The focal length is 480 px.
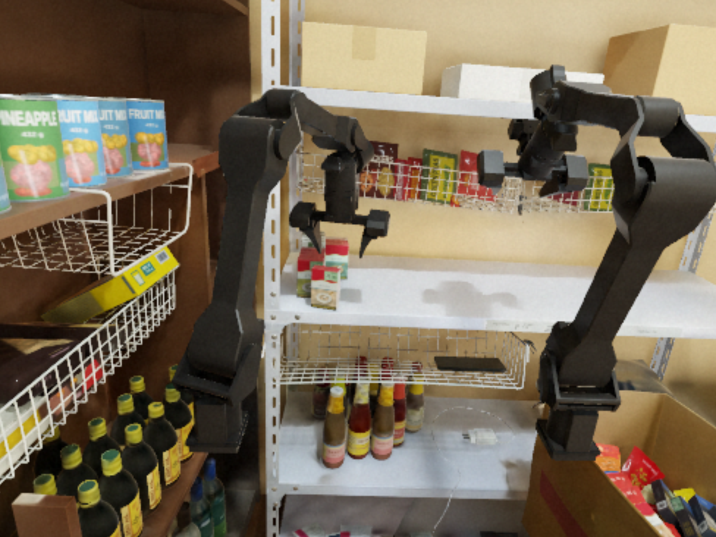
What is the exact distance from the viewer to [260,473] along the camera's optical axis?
1650mm

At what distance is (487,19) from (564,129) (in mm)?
647

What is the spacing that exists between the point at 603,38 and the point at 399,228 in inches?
28.04

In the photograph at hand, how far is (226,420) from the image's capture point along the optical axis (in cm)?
59.2

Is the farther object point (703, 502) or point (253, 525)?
point (253, 525)

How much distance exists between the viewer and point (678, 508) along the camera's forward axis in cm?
89.3

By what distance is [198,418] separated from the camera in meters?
0.582

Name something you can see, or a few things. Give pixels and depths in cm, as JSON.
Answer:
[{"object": "sauce bottle", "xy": [386, 398], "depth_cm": 118.7}]

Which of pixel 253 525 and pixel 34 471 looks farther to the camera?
pixel 253 525

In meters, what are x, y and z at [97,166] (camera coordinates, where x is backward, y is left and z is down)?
(-0.649, 0.344, -0.136)

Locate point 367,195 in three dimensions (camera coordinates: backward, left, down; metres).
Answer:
(-1.167, -0.025, -0.179)

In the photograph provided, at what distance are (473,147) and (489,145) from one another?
4.4 centimetres

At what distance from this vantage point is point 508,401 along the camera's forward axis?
152.2cm

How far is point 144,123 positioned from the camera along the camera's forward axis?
780 mm

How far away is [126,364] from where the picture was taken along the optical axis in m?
1.107

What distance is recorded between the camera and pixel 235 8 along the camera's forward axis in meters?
1.067

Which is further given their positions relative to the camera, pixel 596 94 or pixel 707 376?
pixel 707 376

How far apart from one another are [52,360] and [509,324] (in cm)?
80.6
